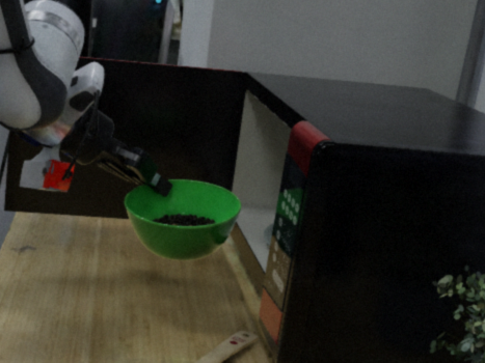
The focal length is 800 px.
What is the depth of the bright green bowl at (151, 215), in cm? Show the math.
Actual size ≈ 14.0 cm
Edges: (129, 219), (236, 219)
Size in pixels = 236 − 129 = 107 px
Distance from the camera = focal length × actual size / size in pixels = 800 × 14.0 / 107 = 104.7 cm
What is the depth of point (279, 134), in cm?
133.0
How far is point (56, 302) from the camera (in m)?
1.086
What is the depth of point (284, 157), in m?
1.341
